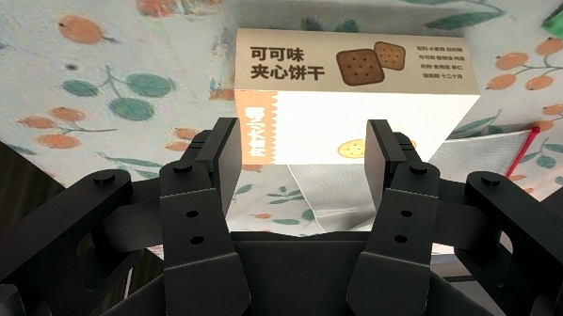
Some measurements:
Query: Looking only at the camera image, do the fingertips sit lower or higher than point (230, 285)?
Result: In the camera image, the fingertips appear higher than point (230, 285).
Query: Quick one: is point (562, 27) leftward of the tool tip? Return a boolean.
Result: False
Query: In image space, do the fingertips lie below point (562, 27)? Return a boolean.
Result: True.
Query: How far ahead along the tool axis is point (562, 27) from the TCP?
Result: Point (562, 27) lies ahead of the gripper tips, along the gripper axis, by 12.6 centimeters.
